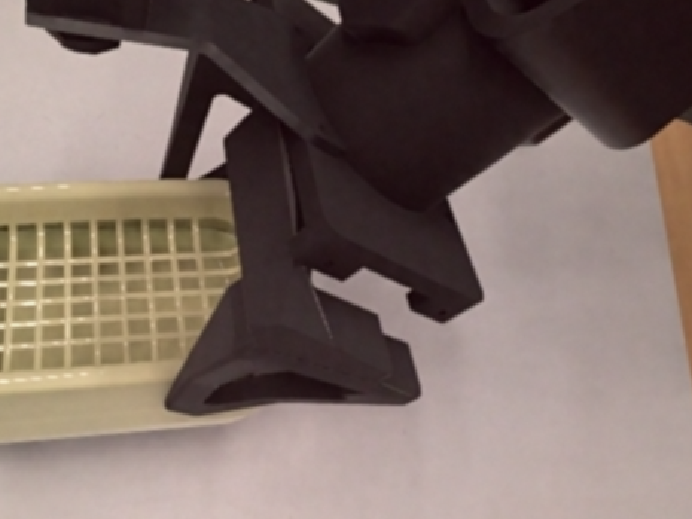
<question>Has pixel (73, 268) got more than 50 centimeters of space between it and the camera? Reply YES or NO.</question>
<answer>NO</answer>
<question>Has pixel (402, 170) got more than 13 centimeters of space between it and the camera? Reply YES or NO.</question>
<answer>YES</answer>
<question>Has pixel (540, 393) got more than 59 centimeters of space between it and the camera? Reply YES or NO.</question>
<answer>NO</answer>
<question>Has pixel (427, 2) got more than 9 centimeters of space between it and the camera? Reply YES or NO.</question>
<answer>YES</answer>
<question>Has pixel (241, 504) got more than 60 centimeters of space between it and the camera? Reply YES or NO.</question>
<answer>NO</answer>
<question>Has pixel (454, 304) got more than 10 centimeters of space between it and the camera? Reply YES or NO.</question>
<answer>YES</answer>
